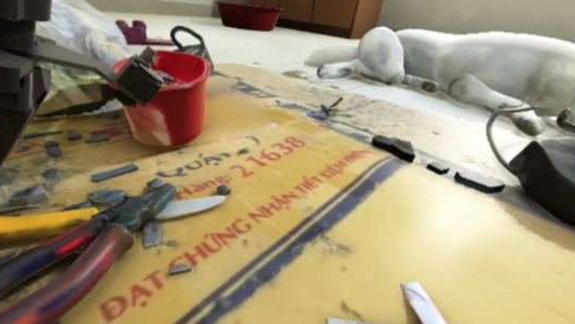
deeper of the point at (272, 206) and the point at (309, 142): point at (309, 142)
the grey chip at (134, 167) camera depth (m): 0.292
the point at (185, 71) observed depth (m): 0.461
